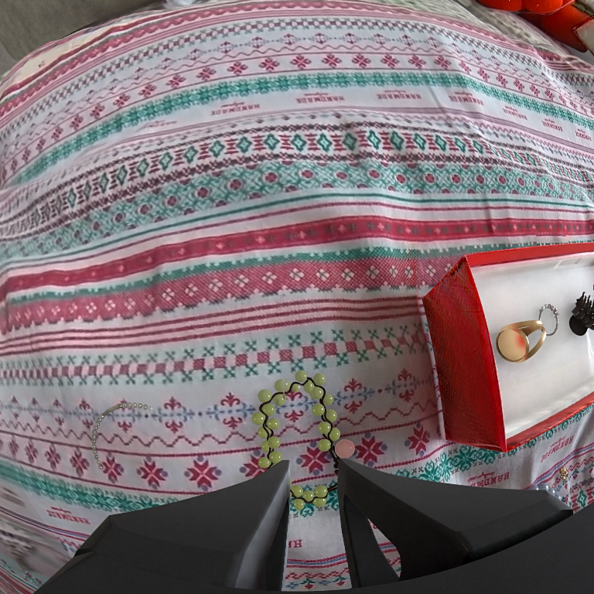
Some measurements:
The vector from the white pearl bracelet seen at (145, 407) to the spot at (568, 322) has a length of 260 mm.
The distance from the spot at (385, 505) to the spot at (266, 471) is 36 mm.
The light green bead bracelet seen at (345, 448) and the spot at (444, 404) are 71 mm apart.
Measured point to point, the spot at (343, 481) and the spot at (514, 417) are 112 mm apart.
